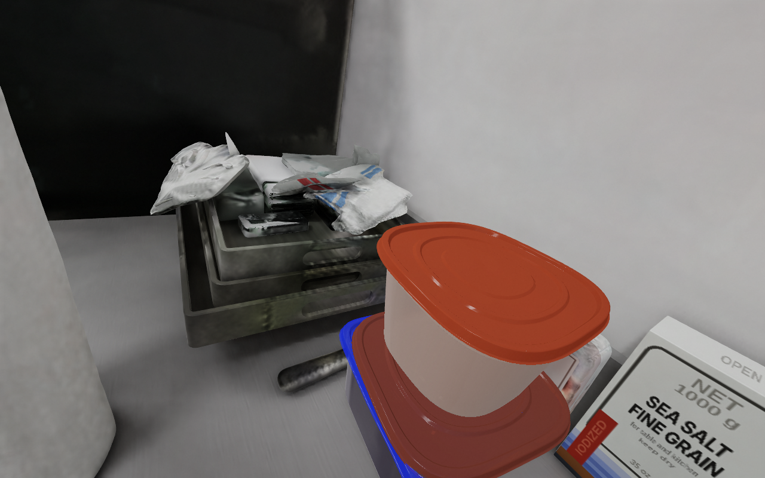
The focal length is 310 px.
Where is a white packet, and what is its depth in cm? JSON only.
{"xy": [347, 209], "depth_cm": 44.9}
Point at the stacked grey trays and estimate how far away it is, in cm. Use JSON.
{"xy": [259, 319], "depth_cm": 31.4}
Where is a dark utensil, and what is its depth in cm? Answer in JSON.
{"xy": [327, 361], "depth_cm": 34.4}
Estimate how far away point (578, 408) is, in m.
0.34
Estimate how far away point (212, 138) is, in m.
0.63
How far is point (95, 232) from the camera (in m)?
0.50
